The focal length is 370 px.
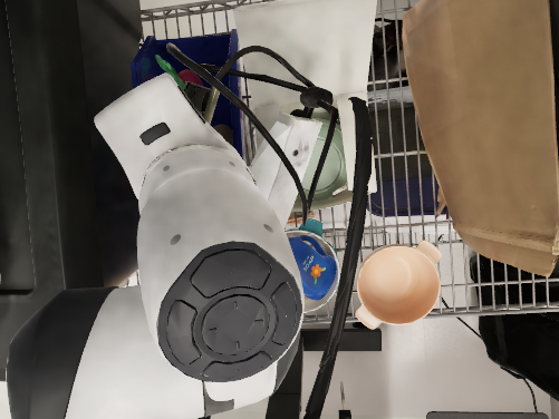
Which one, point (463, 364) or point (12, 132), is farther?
point (463, 364)

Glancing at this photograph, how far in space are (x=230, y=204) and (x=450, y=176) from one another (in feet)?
1.444

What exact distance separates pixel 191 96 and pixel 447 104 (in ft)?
1.110

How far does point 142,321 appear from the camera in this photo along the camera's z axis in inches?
8.88

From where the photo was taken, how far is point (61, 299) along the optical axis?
23.2 centimetres

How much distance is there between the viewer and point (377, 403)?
1.367 m

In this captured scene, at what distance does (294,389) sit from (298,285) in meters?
0.877

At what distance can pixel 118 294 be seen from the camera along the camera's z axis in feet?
0.799

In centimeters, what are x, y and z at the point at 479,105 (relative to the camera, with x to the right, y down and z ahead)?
(23.8, -12.4, 44.0)

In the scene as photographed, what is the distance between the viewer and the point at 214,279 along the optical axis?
0.159m

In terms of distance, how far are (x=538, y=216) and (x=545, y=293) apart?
768 millimetres

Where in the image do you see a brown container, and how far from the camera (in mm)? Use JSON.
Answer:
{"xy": [476, 103], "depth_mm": 443}

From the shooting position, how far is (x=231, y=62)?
11.70 inches

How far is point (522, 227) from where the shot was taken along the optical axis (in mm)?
411

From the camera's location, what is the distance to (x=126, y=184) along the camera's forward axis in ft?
1.675

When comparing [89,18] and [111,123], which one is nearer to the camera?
[111,123]

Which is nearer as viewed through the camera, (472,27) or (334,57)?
(334,57)

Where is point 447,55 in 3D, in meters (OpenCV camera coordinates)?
(0.217, -0.199, 0.475)

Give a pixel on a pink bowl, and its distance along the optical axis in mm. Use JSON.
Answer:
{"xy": [382, 288], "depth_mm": 592}
